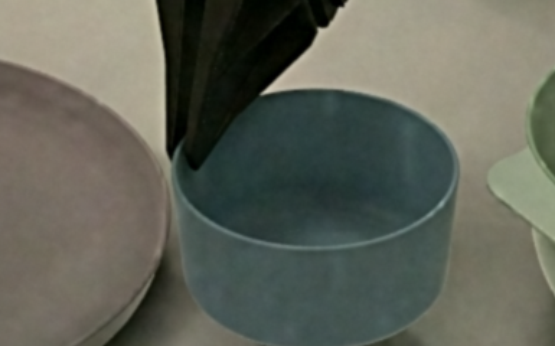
The distance between the lens and point 411,260 is 1.20 m.
From the lens, the blue bowl at 353,248 is about 1.18 m away.
The camera is separated from point 20,15 by 1.49 m.
Comparing point 511,15 and point 228,33, the more distant object is point 511,15.
The z-distance from the camera to point 417,244 is 1.20 m.
